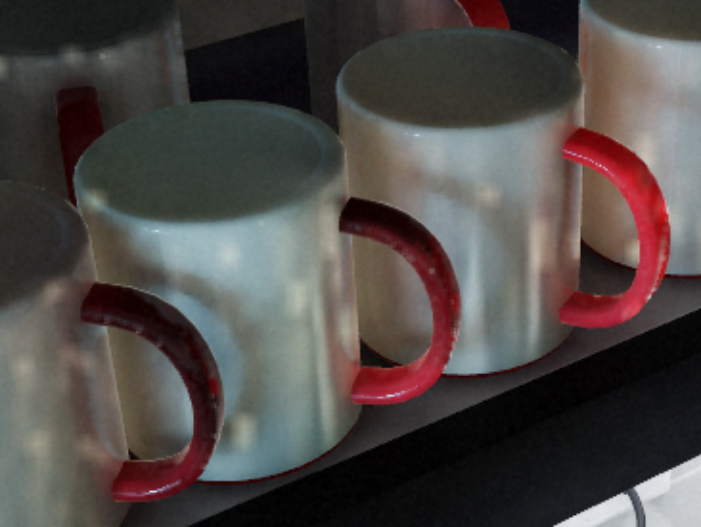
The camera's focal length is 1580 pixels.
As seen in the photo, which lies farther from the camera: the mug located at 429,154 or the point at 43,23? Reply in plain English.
It would be the point at 43,23.

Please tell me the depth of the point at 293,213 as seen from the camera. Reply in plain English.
18.0 inches, roughly.

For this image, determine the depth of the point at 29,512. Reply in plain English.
Somewhere near 17.7 inches.

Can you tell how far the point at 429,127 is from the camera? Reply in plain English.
It's about 19.4 inches away.

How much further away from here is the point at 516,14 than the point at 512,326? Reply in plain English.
10.6 inches.

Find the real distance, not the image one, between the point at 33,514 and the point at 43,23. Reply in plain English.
About 7.9 inches apart.

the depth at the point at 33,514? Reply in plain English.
Roughly 17.8 inches from the viewpoint.

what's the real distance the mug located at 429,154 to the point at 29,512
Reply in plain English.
The distance is about 6.4 inches.

